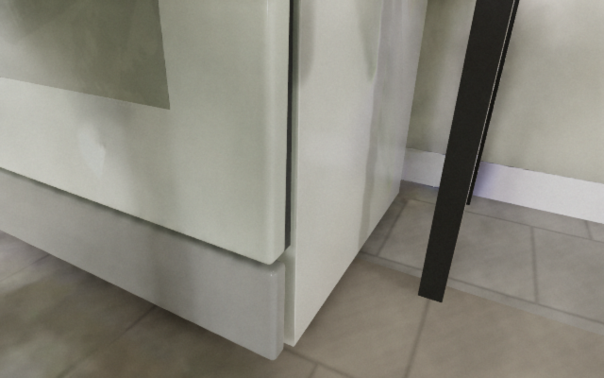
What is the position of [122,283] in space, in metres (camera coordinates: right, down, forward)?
(-0.305, 0.161, 0.661)

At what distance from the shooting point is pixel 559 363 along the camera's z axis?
0.609 meters

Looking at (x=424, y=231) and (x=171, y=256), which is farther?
(x=424, y=231)

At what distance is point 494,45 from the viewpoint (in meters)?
0.525

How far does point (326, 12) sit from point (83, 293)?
0.649m

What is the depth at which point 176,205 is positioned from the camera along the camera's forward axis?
1.644ft

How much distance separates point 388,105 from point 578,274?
53.1 centimetres

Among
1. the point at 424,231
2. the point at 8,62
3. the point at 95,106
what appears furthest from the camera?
the point at 424,231

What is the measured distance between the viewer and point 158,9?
40.0cm

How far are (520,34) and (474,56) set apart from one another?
50.5 cm

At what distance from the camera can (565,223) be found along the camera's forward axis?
0.992m

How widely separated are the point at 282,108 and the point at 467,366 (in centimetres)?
49.3

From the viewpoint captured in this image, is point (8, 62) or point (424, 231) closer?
point (8, 62)

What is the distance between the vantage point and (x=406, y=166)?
117.5 centimetres

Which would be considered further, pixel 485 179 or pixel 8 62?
pixel 485 179

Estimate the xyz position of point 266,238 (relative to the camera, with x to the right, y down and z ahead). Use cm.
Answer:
(-4.1, 5.7, 44.7)

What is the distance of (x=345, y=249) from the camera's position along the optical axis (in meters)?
0.731

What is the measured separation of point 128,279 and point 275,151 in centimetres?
39.9

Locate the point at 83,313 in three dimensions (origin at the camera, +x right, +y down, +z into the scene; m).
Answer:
(-0.381, 0.216, 0.679)

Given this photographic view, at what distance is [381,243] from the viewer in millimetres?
893

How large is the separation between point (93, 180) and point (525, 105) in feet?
3.192

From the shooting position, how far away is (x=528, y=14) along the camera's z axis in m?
0.899

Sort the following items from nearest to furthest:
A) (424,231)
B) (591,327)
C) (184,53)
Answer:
(184,53), (591,327), (424,231)
